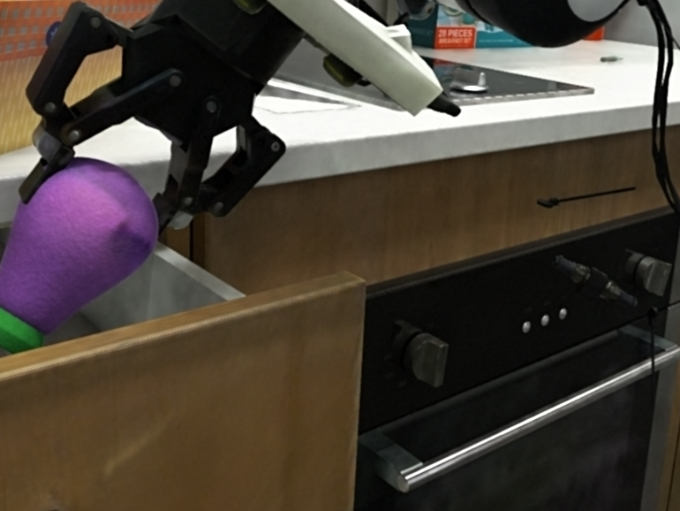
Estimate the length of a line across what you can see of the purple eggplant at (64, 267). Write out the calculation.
Actual size: about 6.1 cm
Endpoints: (16, 208), (91, 301)
Size in the image = sqrt((91 - 16)^2 + (301 - 208)^2) = 119 px
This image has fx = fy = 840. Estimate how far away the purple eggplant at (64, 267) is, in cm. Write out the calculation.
Distance = focal length * actual size / size in the image = 840 * 6.1 / 119 = 43.1 cm
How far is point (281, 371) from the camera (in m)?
0.438
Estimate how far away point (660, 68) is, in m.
0.563
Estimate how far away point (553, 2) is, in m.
0.430
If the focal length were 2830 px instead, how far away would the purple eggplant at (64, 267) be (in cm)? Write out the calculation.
Distance = focal length * actual size / size in the image = 2830 * 6.1 / 119 = 145.1 cm
